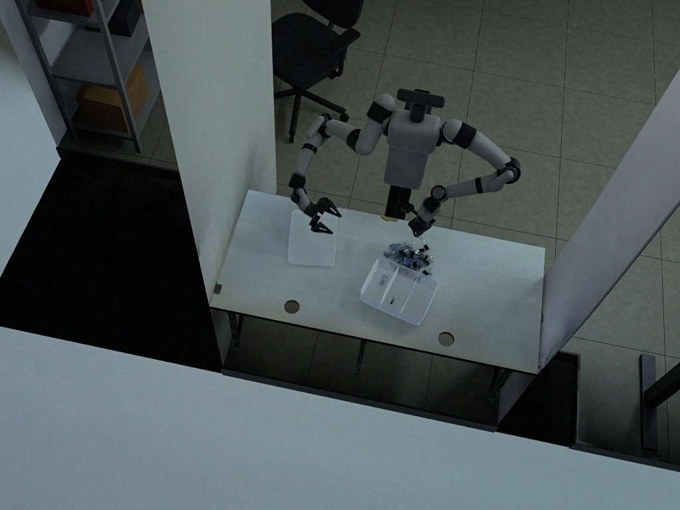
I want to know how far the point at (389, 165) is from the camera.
3.01 metres.
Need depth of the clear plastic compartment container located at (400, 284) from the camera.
3.04 metres.
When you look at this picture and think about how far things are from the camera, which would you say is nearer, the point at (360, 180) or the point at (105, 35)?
The point at (105, 35).
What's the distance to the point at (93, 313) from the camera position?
3.72 metres.
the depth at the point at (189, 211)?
2.37 metres.
